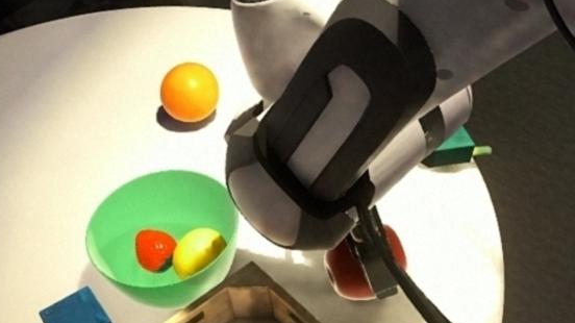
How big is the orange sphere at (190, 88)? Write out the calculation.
Physical size ≈ 7.0 cm
Edge pixels: (190, 62), (190, 121)
Size in the image = 121 − 62 = 59 px
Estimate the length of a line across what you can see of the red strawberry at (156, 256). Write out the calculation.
Physical size ≈ 4.3 cm
Edge pixels: (156, 230), (156, 272)
Size in the image = 272 − 230 = 42 px
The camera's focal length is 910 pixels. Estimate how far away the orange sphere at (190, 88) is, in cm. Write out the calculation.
Distance from the camera = focal length × physical size ÷ size in the image = 910 × 7.0 ÷ 59 = 108.0 cm
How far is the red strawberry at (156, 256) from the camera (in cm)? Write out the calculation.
Distance from the camera = focal length × physical size ÷ size in the image = 910 × 4.3 ÷ 42 = 93.2 cm
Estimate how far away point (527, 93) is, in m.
2.606
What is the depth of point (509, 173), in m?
2.407
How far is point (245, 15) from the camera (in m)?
0.626
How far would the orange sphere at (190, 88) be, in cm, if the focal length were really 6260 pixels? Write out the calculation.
Distance from the camera = focal length × physical size ÷ size in the image = 6260 × 7.0 ÷ 59 = 742.7 cm
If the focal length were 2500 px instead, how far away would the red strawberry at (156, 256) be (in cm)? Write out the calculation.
Distance from the camera = focal length × physical size ÷ size in the image = 2500 × 4.3 ÷ 42 = 256.0 cm
